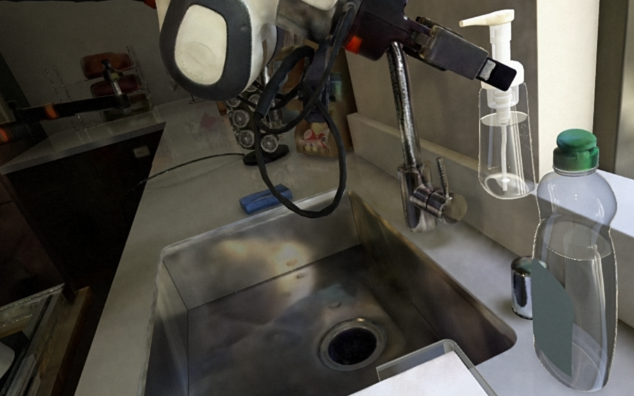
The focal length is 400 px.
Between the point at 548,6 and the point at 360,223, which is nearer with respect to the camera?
the point at 548,6

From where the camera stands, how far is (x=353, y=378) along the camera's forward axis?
2.078 feet

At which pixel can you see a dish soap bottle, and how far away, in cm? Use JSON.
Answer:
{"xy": [582, 216], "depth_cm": 27.3}

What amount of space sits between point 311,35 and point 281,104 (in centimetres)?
14.4

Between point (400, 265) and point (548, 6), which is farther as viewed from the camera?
point (400, 265)

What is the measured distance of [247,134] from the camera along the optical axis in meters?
1.180

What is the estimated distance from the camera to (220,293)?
0.918m

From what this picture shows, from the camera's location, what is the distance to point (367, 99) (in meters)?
0.958

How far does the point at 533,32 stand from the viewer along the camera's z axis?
1.388ft

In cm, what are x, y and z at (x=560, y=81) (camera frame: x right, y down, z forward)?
(27.7, -13.3, 44.5)

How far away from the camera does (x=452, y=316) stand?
0.572 metres

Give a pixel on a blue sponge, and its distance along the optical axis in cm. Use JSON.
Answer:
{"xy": [255, 203], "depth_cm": 89.6}

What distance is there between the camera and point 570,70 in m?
0.444

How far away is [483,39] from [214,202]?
0.727 meters

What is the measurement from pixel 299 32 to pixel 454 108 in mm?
328

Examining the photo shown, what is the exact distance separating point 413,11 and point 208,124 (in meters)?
1.580

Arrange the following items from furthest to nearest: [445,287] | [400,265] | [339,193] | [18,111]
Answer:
[18,111], [400,265], [445,287], [339,193]

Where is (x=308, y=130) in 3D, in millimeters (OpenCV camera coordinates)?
(-24, -196, 1186)

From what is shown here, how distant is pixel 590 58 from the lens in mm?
446

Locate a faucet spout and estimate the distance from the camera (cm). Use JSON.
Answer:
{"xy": [410, 130], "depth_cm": 58.9}

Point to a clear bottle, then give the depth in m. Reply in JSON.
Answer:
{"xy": [499, 137], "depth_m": 0.405}
